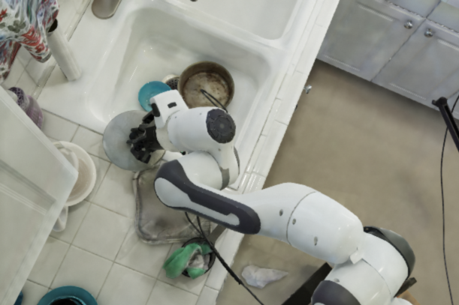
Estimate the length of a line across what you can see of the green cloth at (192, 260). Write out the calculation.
Real size ≈ 11.2 cm
Edge pixels: (166, 271), (209, 254)
Apparent size = √((209 − 166)² + (271 − 254)²) = 46 px
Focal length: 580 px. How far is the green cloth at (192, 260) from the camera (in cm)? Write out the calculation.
Distance from the camera = focal length × real size ÷ apparent size = 580 × 11.2 ÷ 46 = 141.2 cm
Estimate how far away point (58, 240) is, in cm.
140.4
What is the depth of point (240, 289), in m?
2.344
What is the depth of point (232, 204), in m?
1.039
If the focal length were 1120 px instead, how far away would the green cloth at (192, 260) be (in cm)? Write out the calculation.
Distance from the camera = focal length × real size ÷ apparent size = 1120 × 11.2 ÷ 46 = 272.7 cm
